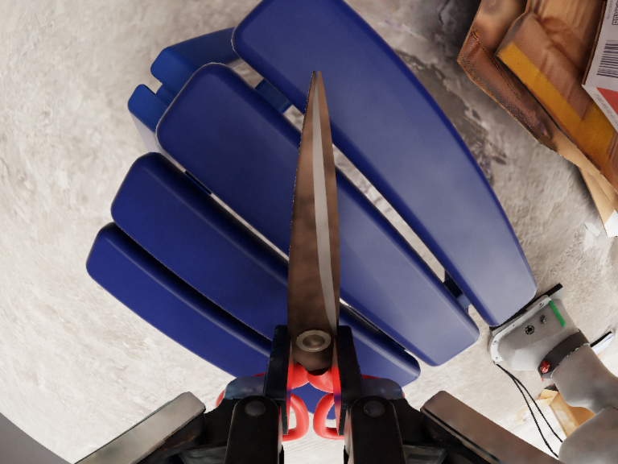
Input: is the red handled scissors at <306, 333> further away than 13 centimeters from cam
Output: No
